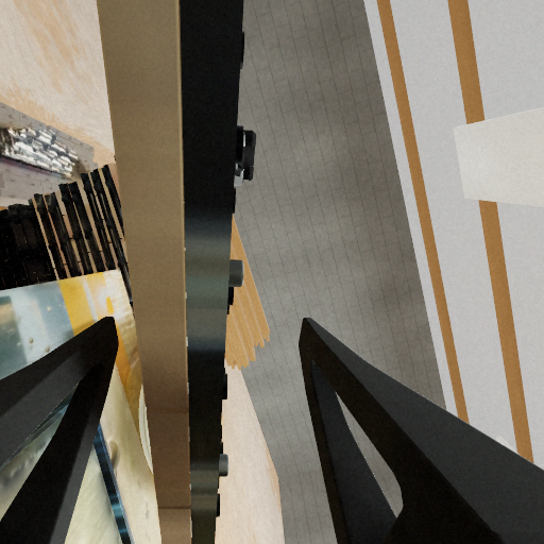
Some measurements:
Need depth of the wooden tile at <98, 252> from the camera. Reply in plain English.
The depth of the wooden tile at <98, 252> is 56.4cm.
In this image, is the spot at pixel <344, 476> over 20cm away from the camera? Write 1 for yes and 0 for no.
0
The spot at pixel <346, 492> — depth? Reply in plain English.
Relative to the camera, the spot at pixel <346, 492> sits at a depth of 9.1cm.
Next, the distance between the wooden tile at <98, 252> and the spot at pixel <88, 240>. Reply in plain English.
The segment joining the wooden tile at <98, 252> and the spot at pixel <88, 240> has a length of 3.0cm.
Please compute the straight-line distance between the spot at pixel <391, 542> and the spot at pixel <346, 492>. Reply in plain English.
The distance separating the spot at pixel <391, 542> and the spot at pixel <346, 492> is roughly 2.6cm.
